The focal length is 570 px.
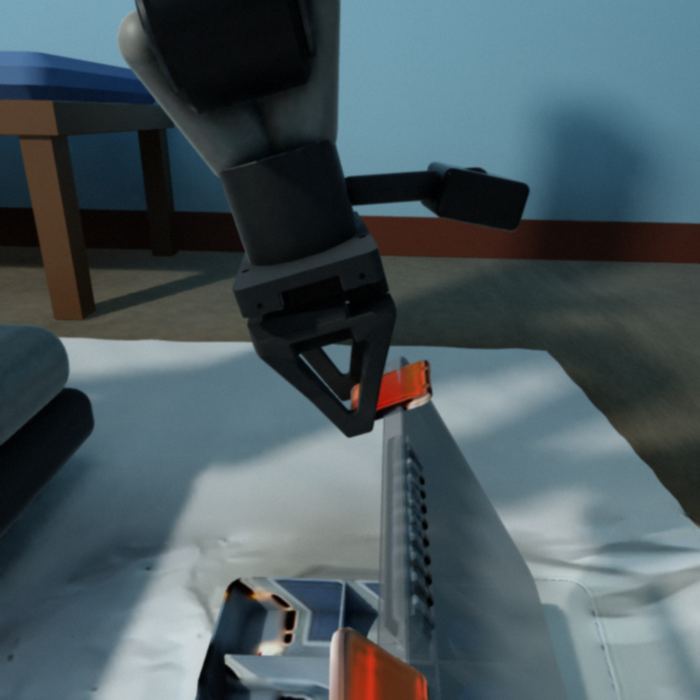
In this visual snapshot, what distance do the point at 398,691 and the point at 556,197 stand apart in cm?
172.7

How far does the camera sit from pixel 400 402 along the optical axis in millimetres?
302

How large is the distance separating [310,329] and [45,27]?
5.821 ft

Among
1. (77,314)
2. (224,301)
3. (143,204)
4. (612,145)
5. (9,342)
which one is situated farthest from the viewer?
(143,204)

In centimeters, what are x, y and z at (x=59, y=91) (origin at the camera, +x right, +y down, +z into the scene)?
(-54.4, -48.5, 106.2)

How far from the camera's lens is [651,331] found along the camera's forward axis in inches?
46.16

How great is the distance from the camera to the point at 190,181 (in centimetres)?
170.4

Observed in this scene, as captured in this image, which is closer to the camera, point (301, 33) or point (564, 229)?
point (301, 33)

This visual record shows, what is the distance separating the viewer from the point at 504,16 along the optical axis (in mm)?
1508

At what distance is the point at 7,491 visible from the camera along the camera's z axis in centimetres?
51.1

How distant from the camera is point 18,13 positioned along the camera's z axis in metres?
1.55

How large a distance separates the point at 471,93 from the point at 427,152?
0.633ft

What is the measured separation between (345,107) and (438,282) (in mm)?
580

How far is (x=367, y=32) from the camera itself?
5.036 ft

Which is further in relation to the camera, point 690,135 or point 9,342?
point 690,135

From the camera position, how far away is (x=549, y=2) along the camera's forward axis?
149.3cm

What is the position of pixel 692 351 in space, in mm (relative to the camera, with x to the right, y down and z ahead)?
(654, 2, 1080)

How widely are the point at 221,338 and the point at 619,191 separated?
1.27m

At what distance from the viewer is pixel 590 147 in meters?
1.63

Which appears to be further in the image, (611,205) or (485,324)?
(611,205)

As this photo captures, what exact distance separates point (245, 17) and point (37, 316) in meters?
1.19

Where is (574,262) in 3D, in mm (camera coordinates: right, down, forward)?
(684, -267, 1724)

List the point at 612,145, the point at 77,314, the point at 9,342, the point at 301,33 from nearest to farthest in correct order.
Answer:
the point at 301,33 < the point at 9,342 < the point at 77,314 < the point at 612,145
